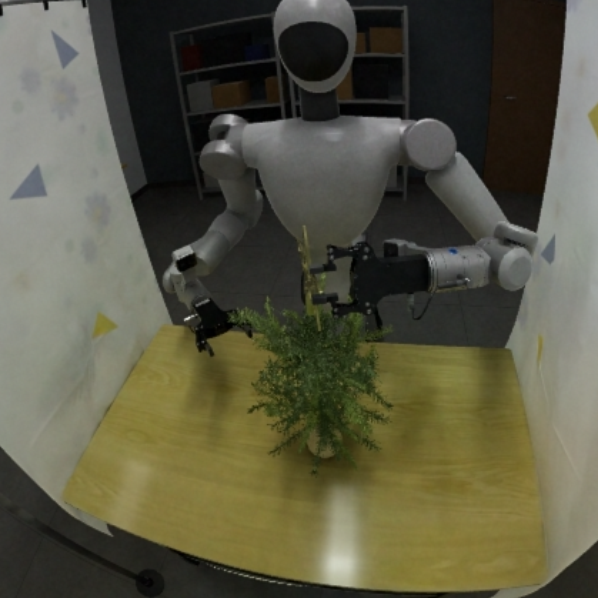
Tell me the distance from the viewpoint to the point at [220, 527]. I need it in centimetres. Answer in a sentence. In camera coordinates, the point at [220, 527] has a depth of 60.1 cm.
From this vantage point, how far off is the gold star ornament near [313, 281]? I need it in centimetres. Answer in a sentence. From the viewpoint of this photo, the gold star ornament near [313, 281] is 45.8 cm away.
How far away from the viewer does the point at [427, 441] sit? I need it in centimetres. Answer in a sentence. Relative to the camera, the point at [427, 441] sits at a depth of 70.6 cm.
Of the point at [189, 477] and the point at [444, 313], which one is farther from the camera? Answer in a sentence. Of the point at [444, 313] and the point at [189, 477], the more remote from the camera is the point at [444, 313].
